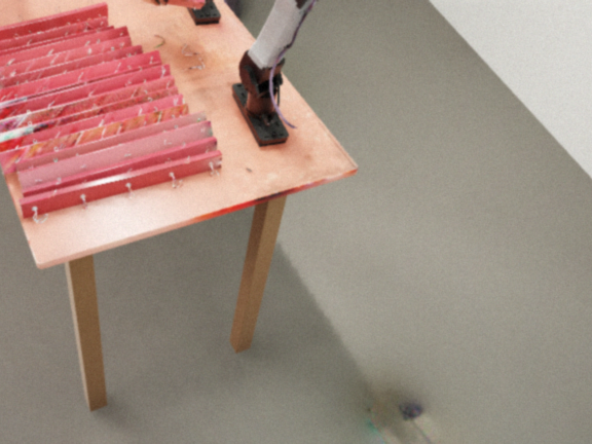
The segment joining the red rail near x=174, y=169 and the spot at pixel x=132, y=88 has a length of 0.25 m.
Measured from the camera, the red rail near x=174, y=169 is 1.30 m away.
From the look of it, the spot at pixel x=266, y=90 is 1.41 m from the camera.
Along the camera's viewing axis, the spot at pixel x=287, y=135 is 1.44 m out.
In this image, the depth of the spot at pixel x=87, y=329 is roughly 1.50 m.
The segment joining the spot at pixel x=266, y=90 and the spot at pixel x=287, y=135 has a length of 0.11 m.
